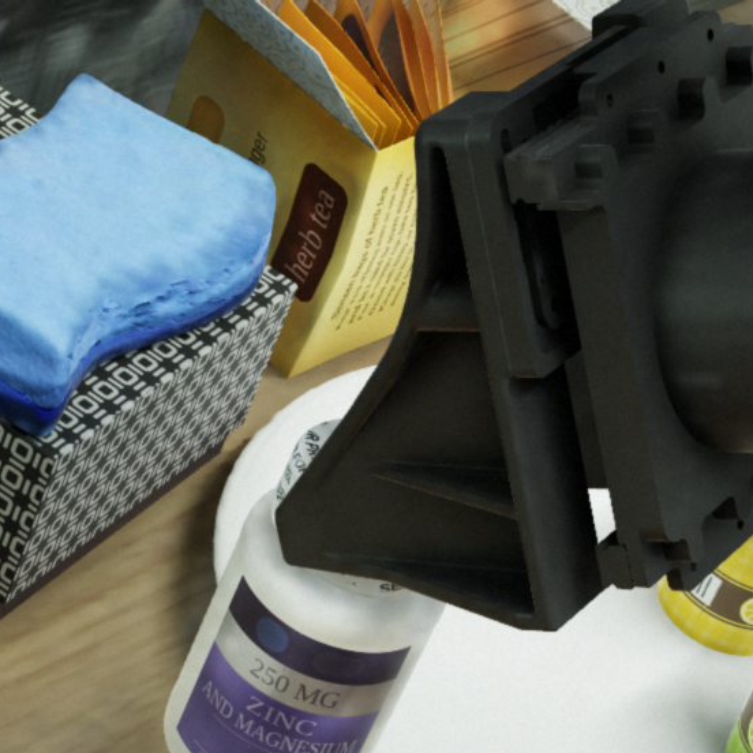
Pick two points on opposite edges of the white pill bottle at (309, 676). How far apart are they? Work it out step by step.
Real span ≈ 4.5 cm
Opposite edges: (201, 623), (391, 717)
Apparent span = sqrt((391 - 201)^2 + (717 - 623)^2) = 212 px
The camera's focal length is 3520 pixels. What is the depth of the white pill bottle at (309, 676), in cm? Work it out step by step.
Depth = focal length * real span / apparent span = 3520 * 4.5 / 212 = 74.7 cm
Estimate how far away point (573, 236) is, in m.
0.63
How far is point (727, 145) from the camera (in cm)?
66.2
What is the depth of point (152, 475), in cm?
88.7
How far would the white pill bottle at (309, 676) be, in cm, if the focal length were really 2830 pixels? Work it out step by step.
Depth = focal length * real span / apparent span = 2830 * 4.5 / 212 = 60.1 cm
